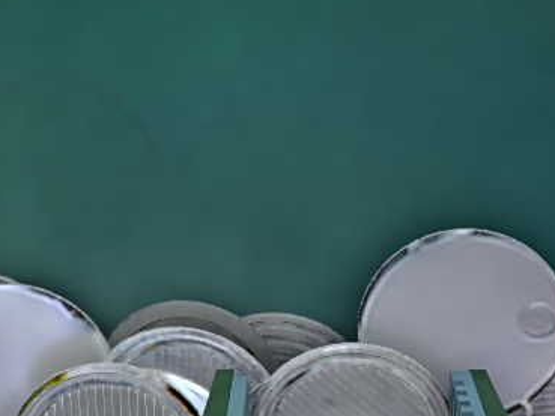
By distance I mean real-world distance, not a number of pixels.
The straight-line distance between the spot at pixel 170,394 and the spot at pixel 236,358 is 1.5 cm.
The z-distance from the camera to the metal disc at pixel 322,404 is 18.7 cm.
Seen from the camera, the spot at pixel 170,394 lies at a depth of 19.1 cm.
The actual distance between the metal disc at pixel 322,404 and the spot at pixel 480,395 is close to 3.1 cm.
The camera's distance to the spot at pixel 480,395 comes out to 17.7 cm.
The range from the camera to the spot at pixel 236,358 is 19.2 cm.
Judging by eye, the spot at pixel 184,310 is 19.7 cm from the camera.
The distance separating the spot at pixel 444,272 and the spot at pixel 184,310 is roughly 5.4 cm.
